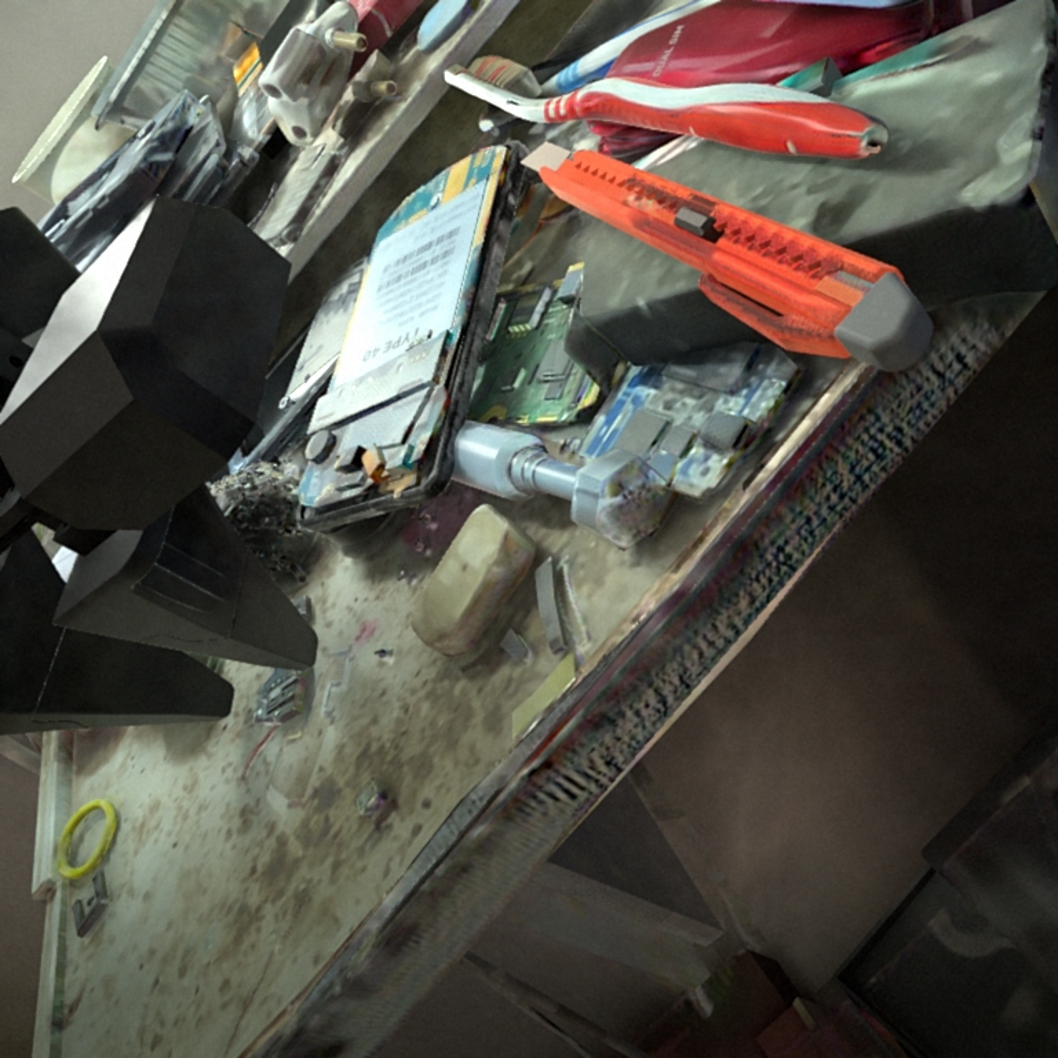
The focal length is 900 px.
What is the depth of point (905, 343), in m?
0.13
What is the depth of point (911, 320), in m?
0.13
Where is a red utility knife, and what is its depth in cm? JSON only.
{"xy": [809, 289], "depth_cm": 14.4}
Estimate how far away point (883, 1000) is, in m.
0.58
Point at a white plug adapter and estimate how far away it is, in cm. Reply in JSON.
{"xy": [292, 83], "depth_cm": 31.3}
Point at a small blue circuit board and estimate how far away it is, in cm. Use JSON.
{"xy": [675, 407], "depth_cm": 19.8}
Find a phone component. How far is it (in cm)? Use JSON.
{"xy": [405, 387], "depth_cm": 24.1}
